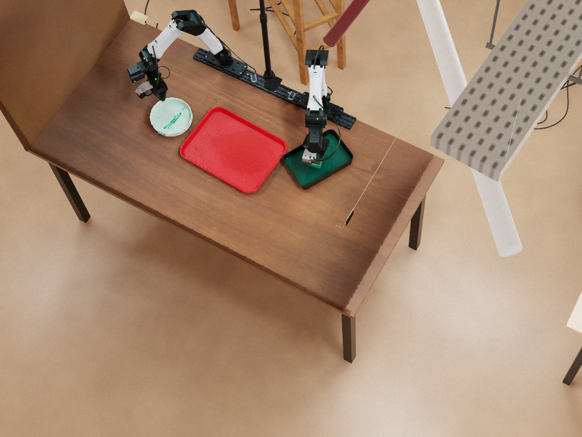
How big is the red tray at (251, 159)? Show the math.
Actual size ~ 40.3 cm
Edges: (195, 127), (271, 171)
Size in pixels = sqrt((271 - 195)**2 + (171 - 127)**2) = 88 px
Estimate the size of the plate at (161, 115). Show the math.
Actual size ~ 18.3 cm
Edges: (150, 116), (191, 116)
Size in pixels = 191 - 150 = 41 px
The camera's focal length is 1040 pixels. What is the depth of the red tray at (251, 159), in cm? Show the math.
Distance from the camera = focal length * actual size / size in pixels = 1040 * 40.3 / 88 = 476.3 cm
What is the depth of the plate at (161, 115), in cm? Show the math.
Distance from the camera = focal length * actual size / size in pixels = 1040 * 18.3 / 41 = 464.2 cm
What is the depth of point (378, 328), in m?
4.960
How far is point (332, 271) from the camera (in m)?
4.271
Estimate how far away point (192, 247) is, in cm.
520.8
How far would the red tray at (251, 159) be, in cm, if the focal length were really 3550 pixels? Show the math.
Distance from the camera = focal length * actual size / size in pixels = 3550 * 40.3 / 88 = 1625.7 cm
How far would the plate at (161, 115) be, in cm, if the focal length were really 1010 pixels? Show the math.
Distance from the camera = focal length * actual size / size in pixels = 1010 * 18.3 / 41 = 450.8 cm
